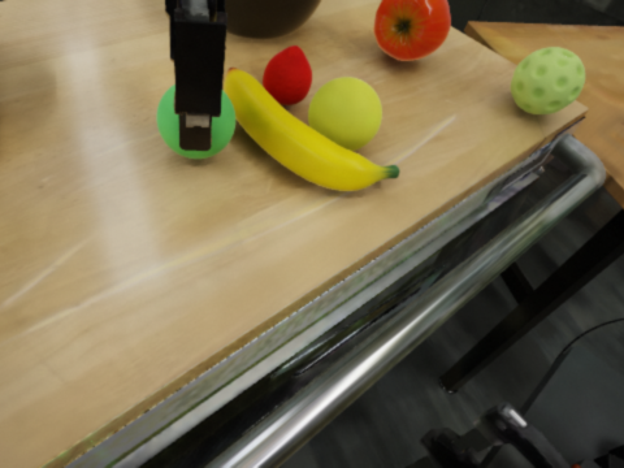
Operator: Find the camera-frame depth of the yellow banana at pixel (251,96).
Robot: About 38.0 cm
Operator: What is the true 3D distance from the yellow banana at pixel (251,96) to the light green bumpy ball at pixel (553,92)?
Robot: About 29.6 cm
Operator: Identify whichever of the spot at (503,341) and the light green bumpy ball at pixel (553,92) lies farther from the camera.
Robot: The spot at (503,341)
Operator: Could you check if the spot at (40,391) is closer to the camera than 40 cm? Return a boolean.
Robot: True
